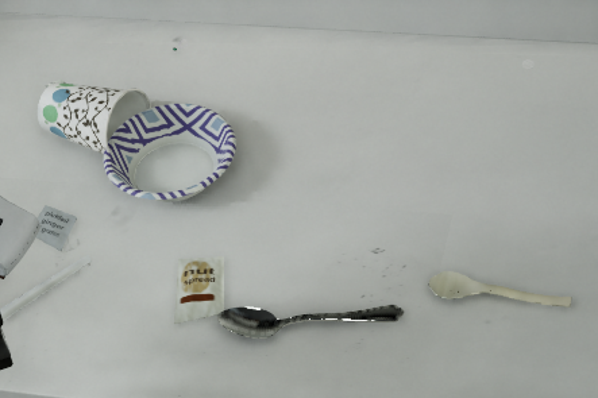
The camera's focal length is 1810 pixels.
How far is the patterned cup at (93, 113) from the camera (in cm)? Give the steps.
Actual size ~ 7.3 cm
Edge pixels: (91, 149), (95, 86)
Size in the image = sqrt((95 - 91)**2 + (149 - 86)**2) = 63 px
Depth = focal length * actual size / size in the image = 1810 * 7.3 / 63 = 209.7 cm
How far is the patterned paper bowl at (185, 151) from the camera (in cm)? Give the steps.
Actual size ~ 15.2 cm
Edge pixels: (103, 153), (234, 153)
Size in the image = 234 - 103 = 131 px
Depth = focal length * actual size / size in the image = 1810 * 15.2 / 131 = 210.0 cm
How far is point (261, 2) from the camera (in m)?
2.191
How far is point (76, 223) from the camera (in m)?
2.053
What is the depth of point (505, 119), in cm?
204.4
